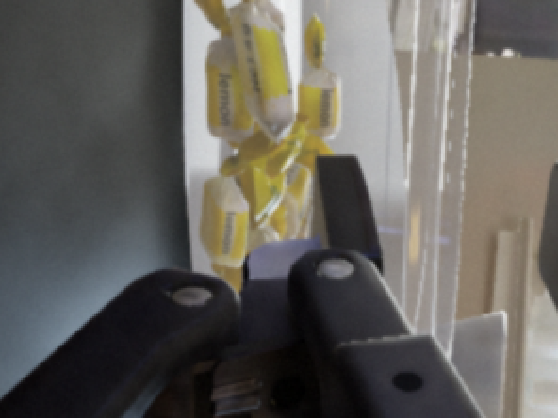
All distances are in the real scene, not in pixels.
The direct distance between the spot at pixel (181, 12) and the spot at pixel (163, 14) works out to 11 millimetres.
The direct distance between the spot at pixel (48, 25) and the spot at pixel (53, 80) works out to 9 millimetres.
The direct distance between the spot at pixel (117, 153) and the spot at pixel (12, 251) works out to 40 millimetres.
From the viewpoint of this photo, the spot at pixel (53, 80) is 157 millimetres away.
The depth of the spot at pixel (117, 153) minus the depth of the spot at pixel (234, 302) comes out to 67 millimetres.
